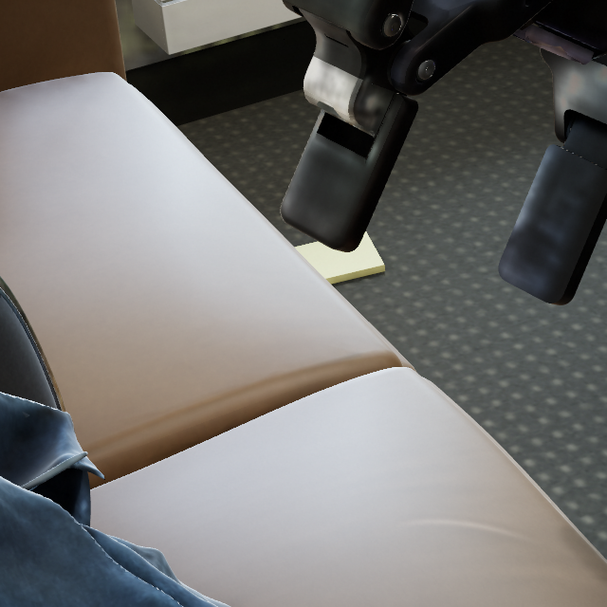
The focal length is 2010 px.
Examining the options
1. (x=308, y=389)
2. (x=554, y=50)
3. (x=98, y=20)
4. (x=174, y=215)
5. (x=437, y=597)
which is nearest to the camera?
(x=554, y=50)

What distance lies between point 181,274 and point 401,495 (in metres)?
0.33

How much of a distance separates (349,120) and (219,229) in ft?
3.74

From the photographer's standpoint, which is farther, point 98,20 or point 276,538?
point 98,20

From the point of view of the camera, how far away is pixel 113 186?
1.63 meters

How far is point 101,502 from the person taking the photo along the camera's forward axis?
51.81 inches

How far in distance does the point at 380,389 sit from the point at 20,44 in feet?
2.04

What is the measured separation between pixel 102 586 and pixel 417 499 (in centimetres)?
30.3

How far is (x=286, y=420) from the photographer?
137.3 centimetres

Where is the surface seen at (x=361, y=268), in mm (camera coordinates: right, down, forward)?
(69, -41, 2395)

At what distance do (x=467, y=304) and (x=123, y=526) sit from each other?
111.0cm

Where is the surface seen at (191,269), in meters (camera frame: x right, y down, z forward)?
(-0.085, -0.025, 1.516)

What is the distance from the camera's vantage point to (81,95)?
1.81m

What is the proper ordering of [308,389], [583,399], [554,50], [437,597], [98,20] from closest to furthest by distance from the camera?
[554,50], [437,597], [308,389], [98,20], [583,399]

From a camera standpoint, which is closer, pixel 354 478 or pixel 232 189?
pixel 354 478

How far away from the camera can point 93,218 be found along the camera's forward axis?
1578 millimetres

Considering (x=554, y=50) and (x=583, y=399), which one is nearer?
(x=554, y=50)

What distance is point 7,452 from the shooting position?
1.10m

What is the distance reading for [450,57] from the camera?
0.45m

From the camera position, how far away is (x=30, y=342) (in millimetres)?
1300

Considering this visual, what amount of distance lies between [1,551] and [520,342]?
4.336 feet

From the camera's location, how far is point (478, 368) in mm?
2217

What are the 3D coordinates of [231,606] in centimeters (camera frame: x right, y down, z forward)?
(-4.1, 17.6, 116.6)
